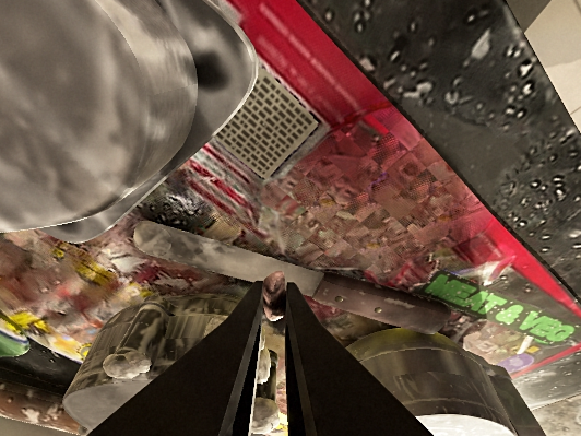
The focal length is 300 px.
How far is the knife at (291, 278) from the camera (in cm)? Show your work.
Physical span ~ 19.8 cm
Endpoints: (133, 235), (447, 321)
Span in the image = sqrt((447 - 133)**2 + (321 - 235)**2) = 326 px
Depth = focal length * physical span / span in the image = 300 * 19.8 / 326 = 18.2 cm
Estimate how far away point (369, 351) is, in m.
0.198
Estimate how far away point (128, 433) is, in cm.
4.3
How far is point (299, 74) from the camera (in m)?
0.131
